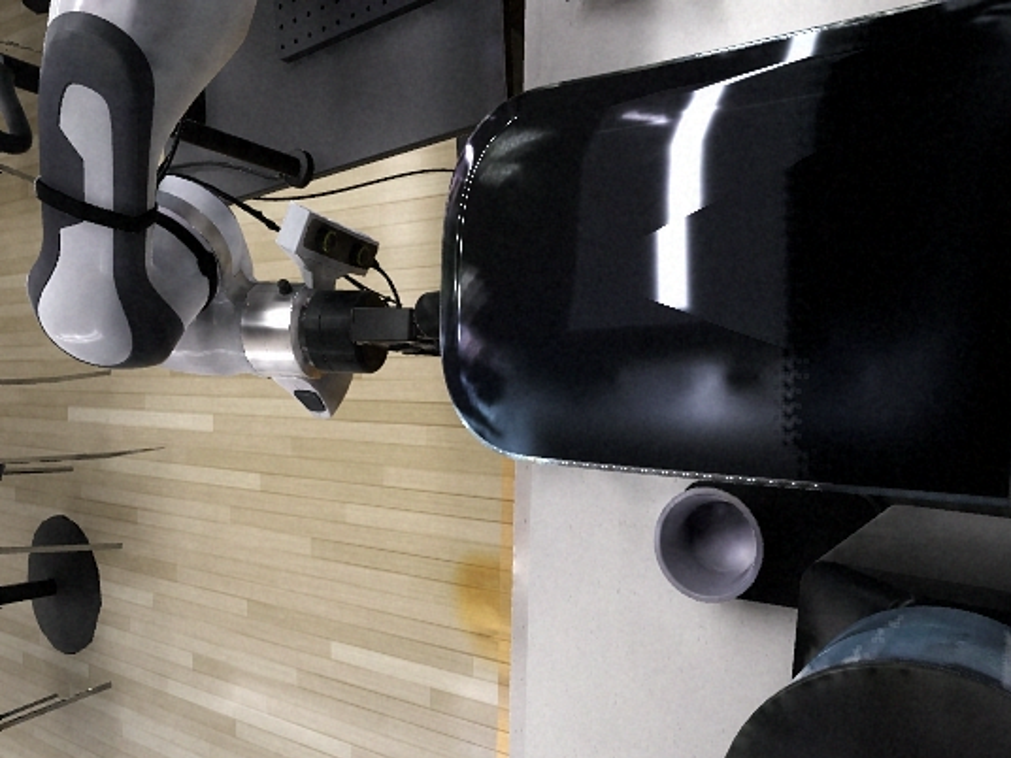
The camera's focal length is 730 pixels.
Prompt: Could you tell me the width of the cup at pixel (715,555)? I need it in centimetres.
Response: Best guess: 8.4 centimeters.

Prompt: The cup at pixel (715,555) is how far from the camera? I need it in centimetres.
Response: Roughly 57.7 centimeters.

